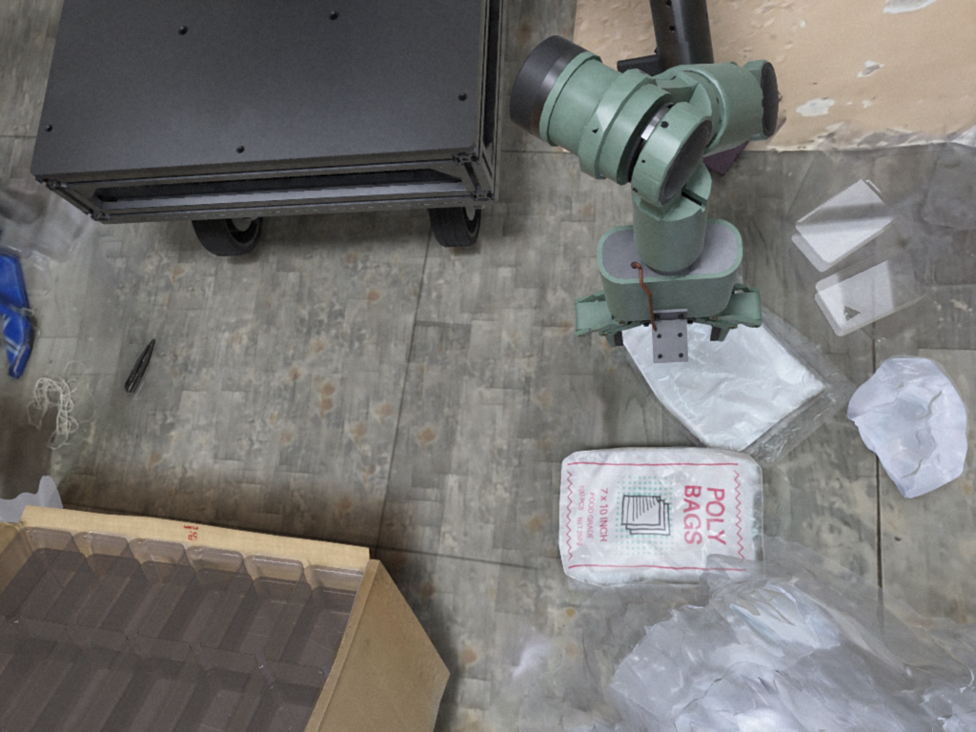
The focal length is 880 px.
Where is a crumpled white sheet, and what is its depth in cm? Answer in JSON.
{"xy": [931, 436], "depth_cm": 99.0}
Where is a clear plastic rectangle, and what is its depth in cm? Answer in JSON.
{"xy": [846, 225], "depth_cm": 114.7}
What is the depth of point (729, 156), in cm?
122.1
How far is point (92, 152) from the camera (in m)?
1.007
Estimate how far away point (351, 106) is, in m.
0.954
